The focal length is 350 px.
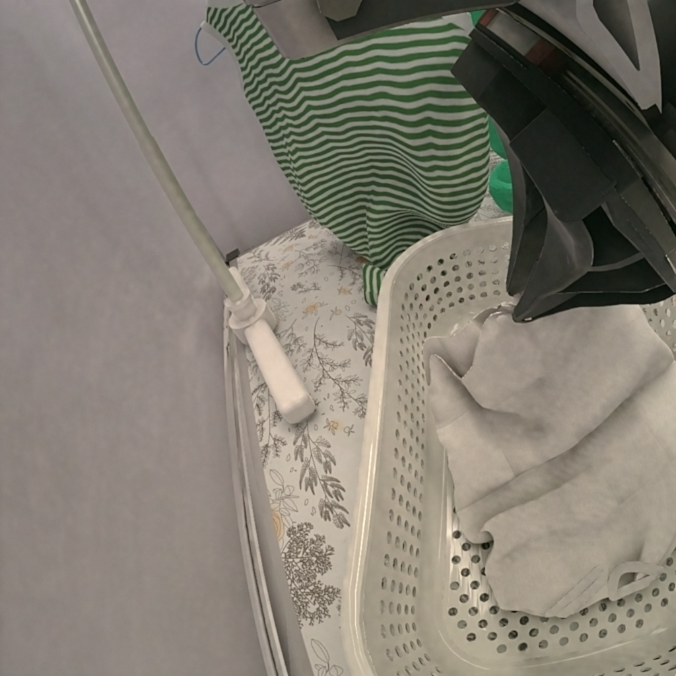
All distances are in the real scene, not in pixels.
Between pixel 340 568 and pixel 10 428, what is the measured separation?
22.2cm

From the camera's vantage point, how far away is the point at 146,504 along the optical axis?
7.10 inches

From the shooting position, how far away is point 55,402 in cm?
14.6

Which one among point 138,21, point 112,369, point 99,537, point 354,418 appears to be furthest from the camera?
point 138,21

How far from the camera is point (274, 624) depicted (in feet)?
0.667

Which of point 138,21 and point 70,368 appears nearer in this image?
point 70,368

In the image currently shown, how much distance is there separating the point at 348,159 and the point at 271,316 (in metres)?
0.207

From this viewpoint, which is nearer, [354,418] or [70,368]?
[70,368]

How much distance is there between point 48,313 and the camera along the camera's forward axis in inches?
6.52

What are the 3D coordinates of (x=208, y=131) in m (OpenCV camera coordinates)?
(-0.235, -0.374, 0.521)

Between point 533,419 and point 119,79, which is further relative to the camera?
point 119,79

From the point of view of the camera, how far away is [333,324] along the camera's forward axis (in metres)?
0.396

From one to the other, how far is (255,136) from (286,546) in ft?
2.073

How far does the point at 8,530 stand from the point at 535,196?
24.2 cm

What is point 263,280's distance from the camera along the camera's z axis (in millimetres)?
534

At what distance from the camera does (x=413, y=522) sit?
0.616 ft

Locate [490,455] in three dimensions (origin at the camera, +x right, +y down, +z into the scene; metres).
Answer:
(0.096, 0.074, 0.194)

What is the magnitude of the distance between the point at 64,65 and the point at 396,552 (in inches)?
23.42

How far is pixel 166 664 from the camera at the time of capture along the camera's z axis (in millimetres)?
109

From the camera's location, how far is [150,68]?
414 millimetres

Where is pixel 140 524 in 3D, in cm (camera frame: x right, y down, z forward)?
(-11.9, 11.2, 16.5)

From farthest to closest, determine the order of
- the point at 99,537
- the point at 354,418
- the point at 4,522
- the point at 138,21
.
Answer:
the point at 138,21
the point at 354,418
the point at 99,537
the point at 4,522

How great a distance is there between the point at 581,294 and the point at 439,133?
0.172m
